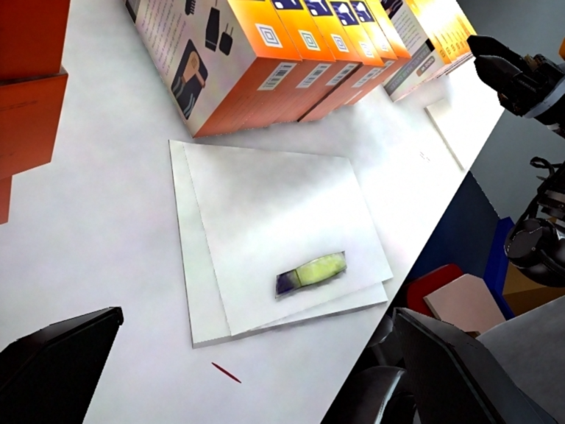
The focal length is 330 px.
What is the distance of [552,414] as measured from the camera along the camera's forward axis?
0.18 m

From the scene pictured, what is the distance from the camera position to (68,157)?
0.24m

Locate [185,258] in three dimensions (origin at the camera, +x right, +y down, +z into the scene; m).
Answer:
(-0.078, 0.037, 0.265)

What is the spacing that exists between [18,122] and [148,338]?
0.566 ft

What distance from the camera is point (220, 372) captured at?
0.25m

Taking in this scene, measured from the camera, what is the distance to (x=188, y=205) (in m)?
0.29

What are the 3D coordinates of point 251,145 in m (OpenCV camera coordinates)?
(-0.034, -0.073, 0.366)

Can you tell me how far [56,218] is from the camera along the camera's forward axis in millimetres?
222

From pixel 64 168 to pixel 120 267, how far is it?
81 mm

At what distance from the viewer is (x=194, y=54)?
282 millimetres

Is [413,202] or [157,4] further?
[413,202]

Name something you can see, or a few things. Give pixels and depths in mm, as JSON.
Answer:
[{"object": "orange box", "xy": [296, 25], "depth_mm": 295}, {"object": "white sheet", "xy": [212, 329], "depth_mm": 256}]

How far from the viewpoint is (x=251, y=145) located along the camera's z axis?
14.44 inches

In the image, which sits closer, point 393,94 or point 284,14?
point 284,14

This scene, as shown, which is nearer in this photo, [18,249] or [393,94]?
[18,249]

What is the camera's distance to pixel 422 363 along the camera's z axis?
7.9 cm

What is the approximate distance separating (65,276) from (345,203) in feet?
1.02

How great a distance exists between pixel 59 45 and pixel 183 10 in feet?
0.75
